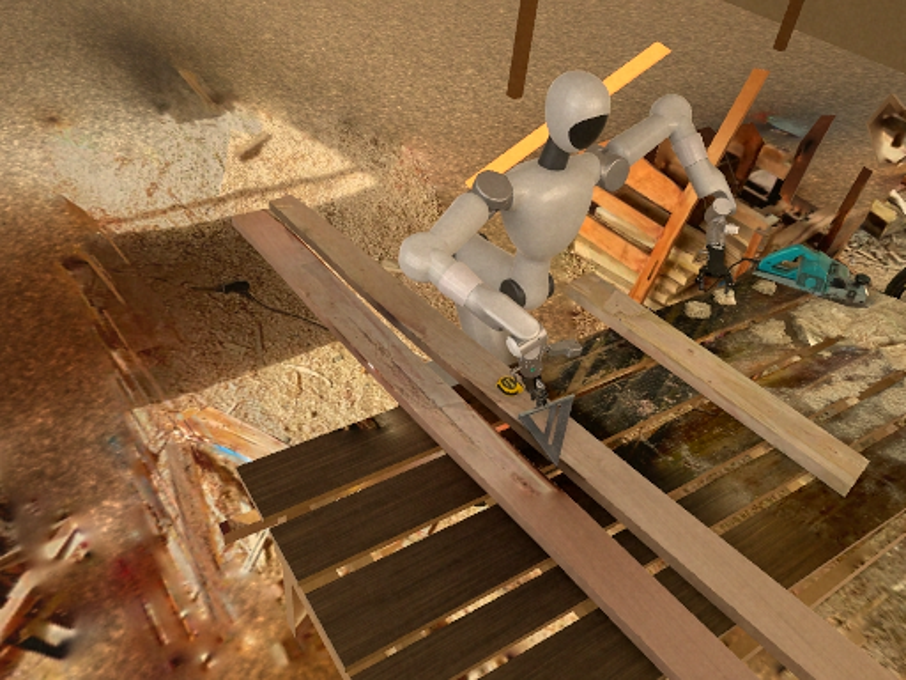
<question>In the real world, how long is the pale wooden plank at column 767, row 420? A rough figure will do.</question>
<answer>~1.0 m</answer>
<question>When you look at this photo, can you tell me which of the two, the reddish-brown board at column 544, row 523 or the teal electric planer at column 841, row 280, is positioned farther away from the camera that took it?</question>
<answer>The teal electric planer</answer>
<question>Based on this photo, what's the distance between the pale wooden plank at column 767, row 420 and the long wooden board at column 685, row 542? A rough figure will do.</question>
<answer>~0.5 m</answer>
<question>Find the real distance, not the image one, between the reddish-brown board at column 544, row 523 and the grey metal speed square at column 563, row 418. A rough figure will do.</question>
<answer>~0.3 m</answer>
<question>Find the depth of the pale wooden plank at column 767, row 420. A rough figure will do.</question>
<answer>~2.1 m</answer>
